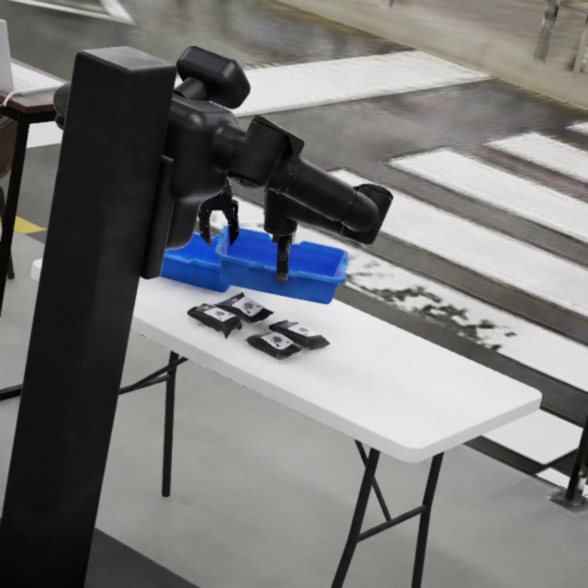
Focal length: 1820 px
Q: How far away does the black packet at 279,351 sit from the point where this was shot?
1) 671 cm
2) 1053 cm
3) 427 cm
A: 3
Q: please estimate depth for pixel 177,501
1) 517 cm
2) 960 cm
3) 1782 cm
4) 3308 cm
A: 1
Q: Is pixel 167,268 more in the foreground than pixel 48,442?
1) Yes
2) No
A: 2
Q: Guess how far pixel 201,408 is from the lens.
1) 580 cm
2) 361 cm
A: 1
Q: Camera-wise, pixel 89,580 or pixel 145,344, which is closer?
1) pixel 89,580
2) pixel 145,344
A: 1
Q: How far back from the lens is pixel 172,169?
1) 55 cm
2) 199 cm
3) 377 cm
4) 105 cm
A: 3
